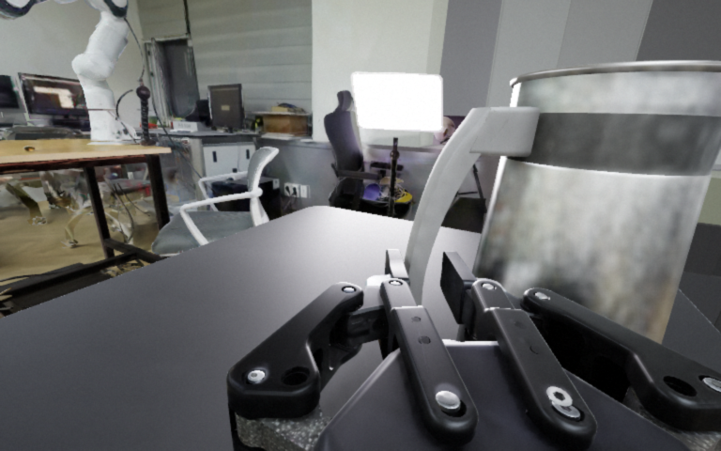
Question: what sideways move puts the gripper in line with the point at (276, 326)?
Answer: 12.2 cm to the left.

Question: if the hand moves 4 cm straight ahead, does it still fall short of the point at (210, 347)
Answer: Yes.

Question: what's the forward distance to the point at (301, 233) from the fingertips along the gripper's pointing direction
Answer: Approximately 40.1 cm.

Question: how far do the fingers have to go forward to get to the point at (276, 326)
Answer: The point at (276, 326): 11.9 cm.

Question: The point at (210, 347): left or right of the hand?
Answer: For the point at (210, 347), it's left.

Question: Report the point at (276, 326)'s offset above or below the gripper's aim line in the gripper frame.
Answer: The TCP, moving up or down in the gripper's own frame to center on the point at (276, 326), needs to go 12.9 cm down.

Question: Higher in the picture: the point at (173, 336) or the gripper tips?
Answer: The gripper tips are higher in the picture.

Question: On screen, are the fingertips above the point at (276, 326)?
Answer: Yes.

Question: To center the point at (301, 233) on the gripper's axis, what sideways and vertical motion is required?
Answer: The sideways and vertical offset from the gripper's axis to the point at (301, 233) is 14.7 cm to the left and 12.8 cm down.

